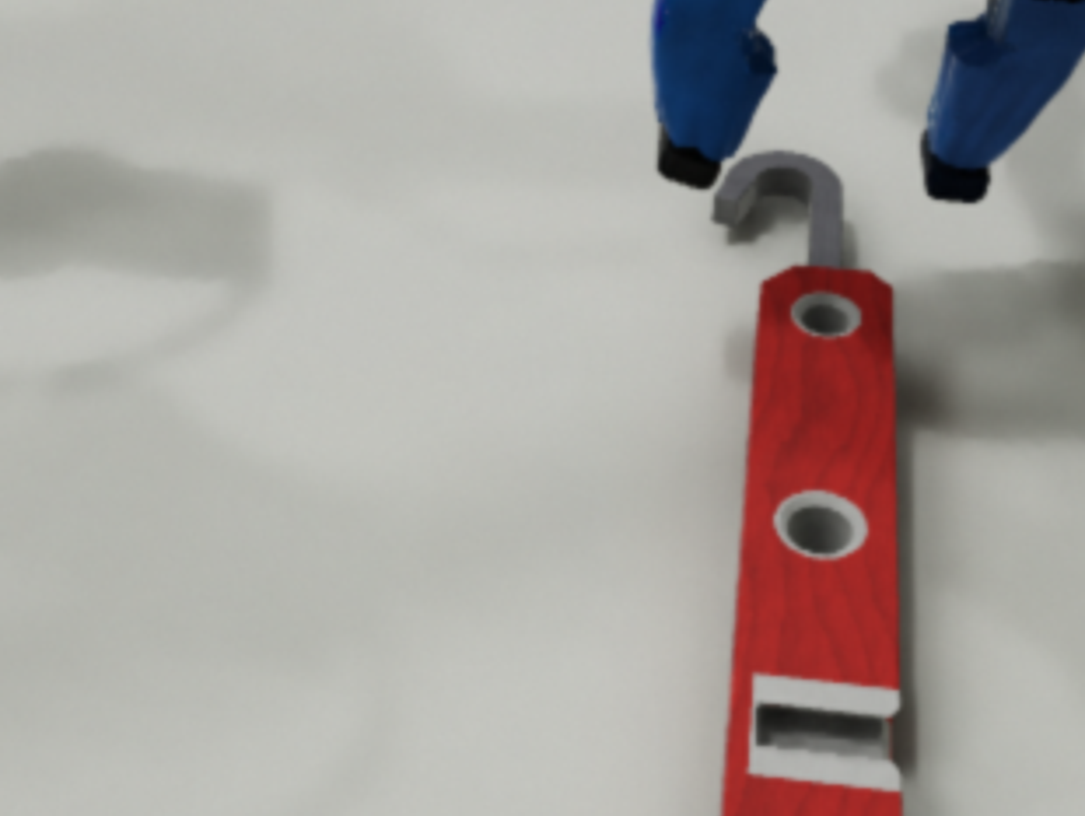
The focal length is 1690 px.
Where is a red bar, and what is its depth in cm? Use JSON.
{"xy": [827, 474], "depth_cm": 27.5}
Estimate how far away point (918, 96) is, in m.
0.382
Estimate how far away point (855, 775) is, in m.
0.233
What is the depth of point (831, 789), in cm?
23.2
